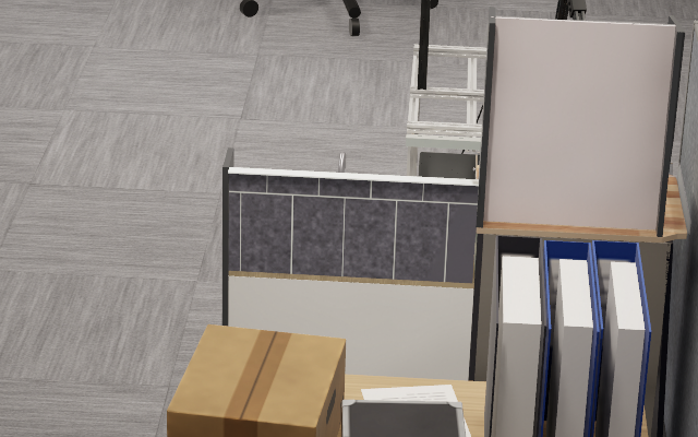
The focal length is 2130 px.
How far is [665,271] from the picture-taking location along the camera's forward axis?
404.1 centimetres

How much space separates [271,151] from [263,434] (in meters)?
2.77

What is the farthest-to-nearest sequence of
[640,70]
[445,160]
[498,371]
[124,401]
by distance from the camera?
[445,160] > [124,401] > [640,70] > [498,371]

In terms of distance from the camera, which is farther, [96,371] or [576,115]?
[96,371]

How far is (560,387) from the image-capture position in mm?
3054

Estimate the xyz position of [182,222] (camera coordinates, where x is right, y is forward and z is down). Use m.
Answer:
(-0.420, 5.384, 0.010)

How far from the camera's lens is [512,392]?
3062mm

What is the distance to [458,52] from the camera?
4.87m

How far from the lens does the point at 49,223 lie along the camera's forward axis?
5356mm

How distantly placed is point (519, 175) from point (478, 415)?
75.8 cm

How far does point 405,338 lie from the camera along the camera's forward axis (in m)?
4.13

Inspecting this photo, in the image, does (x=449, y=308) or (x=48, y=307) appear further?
(x=48, y=307)

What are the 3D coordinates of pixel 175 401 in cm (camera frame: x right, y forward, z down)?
(-25.4, 310.6, 26.6)

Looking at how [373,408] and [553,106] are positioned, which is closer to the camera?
[373,408]

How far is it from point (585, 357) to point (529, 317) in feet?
0.32

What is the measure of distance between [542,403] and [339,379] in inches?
14.43

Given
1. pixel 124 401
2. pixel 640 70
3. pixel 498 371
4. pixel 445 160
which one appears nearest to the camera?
pixel 498 371

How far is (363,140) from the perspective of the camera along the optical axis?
588.4cm

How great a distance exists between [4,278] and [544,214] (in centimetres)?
159.2

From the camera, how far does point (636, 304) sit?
3.08 meters

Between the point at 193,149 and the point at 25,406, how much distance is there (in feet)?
4.62

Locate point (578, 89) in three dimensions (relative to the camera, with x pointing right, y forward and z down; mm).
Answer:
(423, 3923, -238)

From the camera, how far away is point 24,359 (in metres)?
4.73
